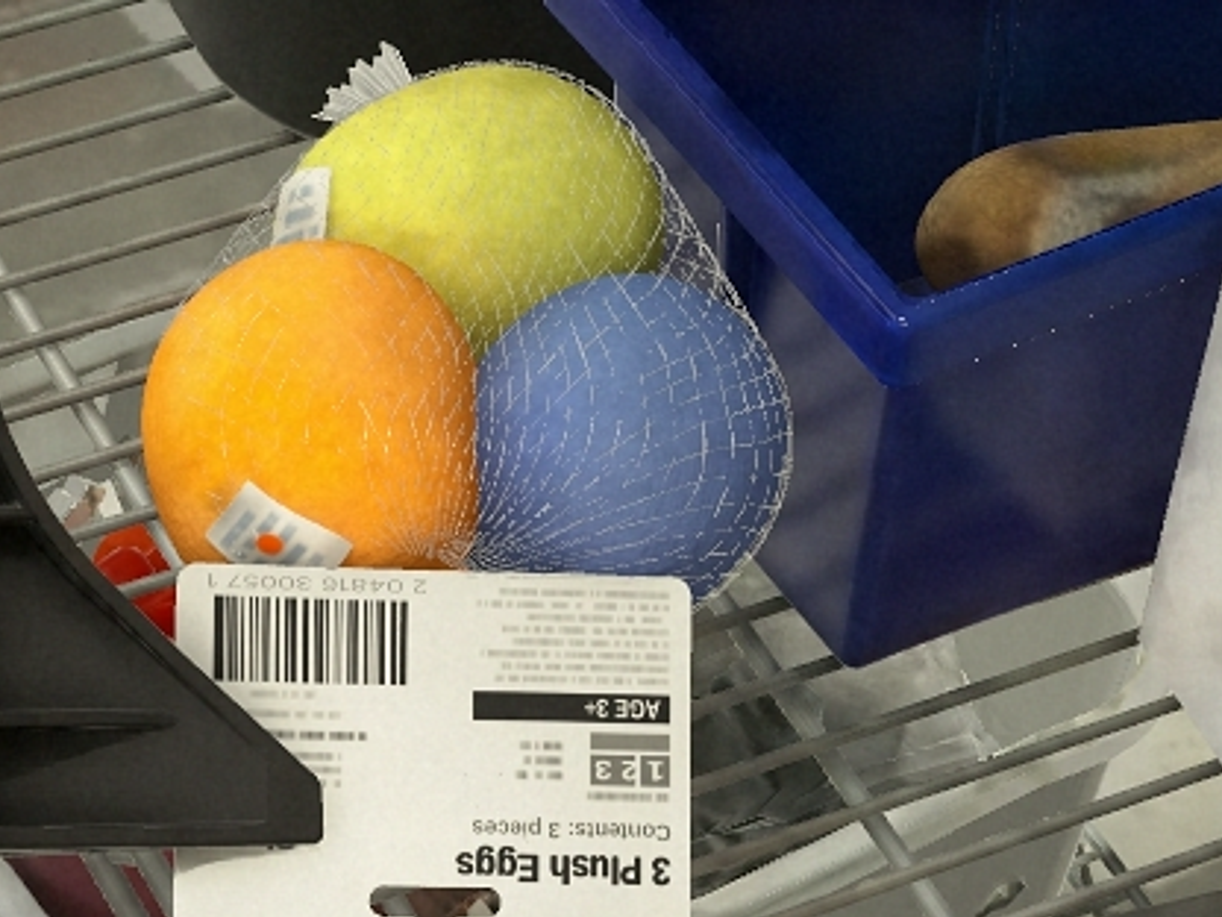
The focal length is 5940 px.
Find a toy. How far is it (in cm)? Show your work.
Location: (459, 307)
Opposite edges: (153, 498), (778, 509)
Span in pixels = √((778 − 153)² + (509 − 498)²) = 625 px
Actual span ≈ 12.5 cm
Depth = focal length × actual span ÷ span in pixels = 5940 × 12.5 ÷ 625 = 118.8 cm
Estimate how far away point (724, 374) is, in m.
1.170
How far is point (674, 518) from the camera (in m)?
1.149
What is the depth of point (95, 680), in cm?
111.0
